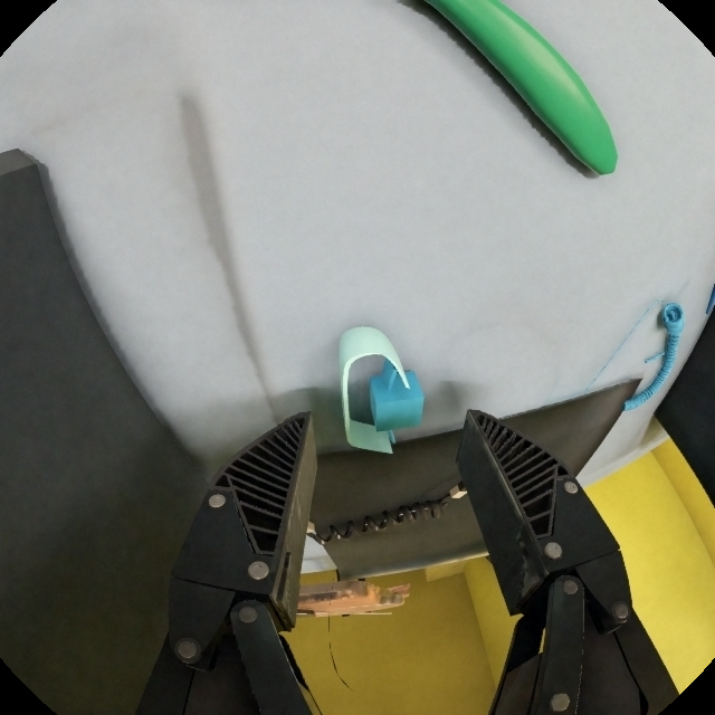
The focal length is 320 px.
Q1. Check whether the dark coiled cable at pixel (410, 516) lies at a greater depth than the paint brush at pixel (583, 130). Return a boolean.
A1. true

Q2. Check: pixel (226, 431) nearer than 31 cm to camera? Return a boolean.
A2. true

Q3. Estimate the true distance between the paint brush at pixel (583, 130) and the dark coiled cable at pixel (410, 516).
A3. roughly 25.1 cm

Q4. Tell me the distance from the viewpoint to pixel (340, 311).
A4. roughly 12.0 cm

